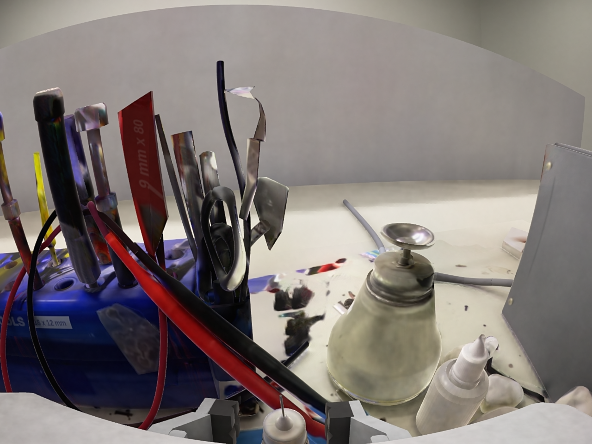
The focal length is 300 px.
So is point (504, 251) left of the fingers, or right of them?
right
Forward distance along the approach axis, fingertips to the glass pump bottle located at (400, 362) in centimeters? Round it.
4
What move do the gripper fingers need, in their own frame, to reach point (66, 290) in centimeters? Round it.
left by 12, up by 5, forward by 1
Tell me how to nudge the arm so it's aiming right at the glass pump bottle located at (400, 362). (Unit: centimeters) Round it.
right by 7, up by 1
